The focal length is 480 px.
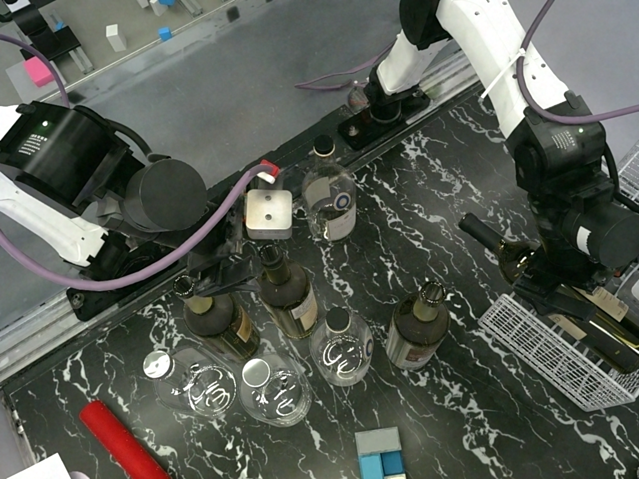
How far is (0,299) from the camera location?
88.4 centimetres

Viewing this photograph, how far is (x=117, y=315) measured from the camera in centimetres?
87.5

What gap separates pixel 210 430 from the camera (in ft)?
2.495

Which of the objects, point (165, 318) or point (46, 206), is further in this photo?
point (165, 318)

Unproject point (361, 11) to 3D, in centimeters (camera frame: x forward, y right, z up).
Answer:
(113.4, 9.9, 54.4)

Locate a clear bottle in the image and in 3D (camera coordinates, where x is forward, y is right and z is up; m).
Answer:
[196,382], at (0.635, -0.164, -0.192)

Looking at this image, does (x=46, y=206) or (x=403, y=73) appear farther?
(x=403, y=73)

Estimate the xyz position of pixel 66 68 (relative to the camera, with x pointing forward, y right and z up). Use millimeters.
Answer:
(1167, -622, 420)

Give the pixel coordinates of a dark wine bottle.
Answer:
(296, 303)

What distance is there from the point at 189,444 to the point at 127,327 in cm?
23.5

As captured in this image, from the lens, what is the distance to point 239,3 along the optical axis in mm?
1177

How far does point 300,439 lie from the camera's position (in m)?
0.745

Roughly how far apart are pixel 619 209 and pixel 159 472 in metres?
0.695

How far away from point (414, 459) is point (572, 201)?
0.458m

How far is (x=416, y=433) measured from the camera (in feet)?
2.417

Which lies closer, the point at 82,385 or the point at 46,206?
the point at 46,206

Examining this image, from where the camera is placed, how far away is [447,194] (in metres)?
0.909

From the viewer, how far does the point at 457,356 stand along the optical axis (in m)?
0.781

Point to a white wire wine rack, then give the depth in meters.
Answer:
(589, 408), 0.710 meters

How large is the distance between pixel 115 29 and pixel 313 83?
1.683 ft
